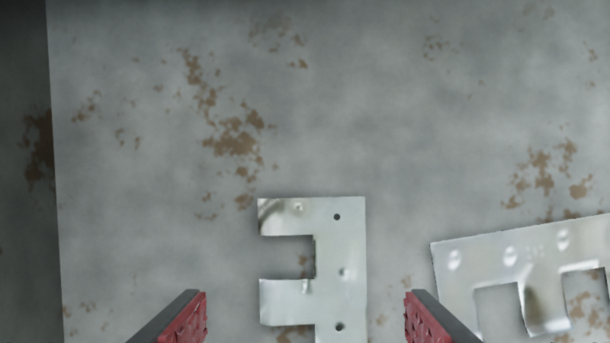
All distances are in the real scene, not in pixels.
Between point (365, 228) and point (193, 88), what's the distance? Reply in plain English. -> Point (193, 88) lies at a distance from point (365, 228) of about 10.8 centimeters.
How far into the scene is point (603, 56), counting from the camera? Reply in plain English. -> Looking through the camera, point (603, 56) is about 19.1 centimeters away.
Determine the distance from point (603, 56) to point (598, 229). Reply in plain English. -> The real-world distance between point (603, 56) and point (598, 229) is approximately 8.4 centimeters.
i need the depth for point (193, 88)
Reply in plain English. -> Measured from the camera, point (193, 88) is 19.1 centimeters away.
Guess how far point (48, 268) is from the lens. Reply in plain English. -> Point (48, 268) appears at a camera distance of 18.4 centimeters.
